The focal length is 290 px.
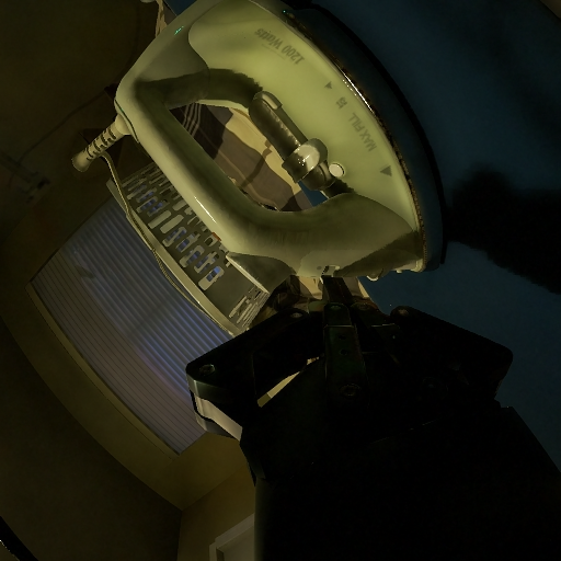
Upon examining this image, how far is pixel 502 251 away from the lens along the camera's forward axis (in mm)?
143

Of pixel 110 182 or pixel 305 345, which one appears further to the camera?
pixel 110 182

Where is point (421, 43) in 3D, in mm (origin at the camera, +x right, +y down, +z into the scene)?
(68, -114, 93)

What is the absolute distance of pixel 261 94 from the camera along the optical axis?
147mm

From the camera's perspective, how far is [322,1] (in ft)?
0.35

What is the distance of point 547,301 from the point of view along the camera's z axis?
0.13 metres

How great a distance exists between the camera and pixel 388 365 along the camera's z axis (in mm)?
88

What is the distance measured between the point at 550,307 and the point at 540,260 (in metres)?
0.04

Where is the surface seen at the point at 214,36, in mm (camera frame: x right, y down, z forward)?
(-36, -132, 113)

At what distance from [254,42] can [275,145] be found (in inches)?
2.74

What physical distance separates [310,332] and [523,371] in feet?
0.73

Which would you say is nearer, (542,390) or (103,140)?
(103,140)

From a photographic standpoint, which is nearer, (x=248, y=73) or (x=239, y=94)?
(x=248, y=73)

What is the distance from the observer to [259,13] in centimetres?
10.8

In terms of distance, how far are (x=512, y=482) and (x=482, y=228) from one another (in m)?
0.17

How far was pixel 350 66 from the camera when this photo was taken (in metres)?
0.12

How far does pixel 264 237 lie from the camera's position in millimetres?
150
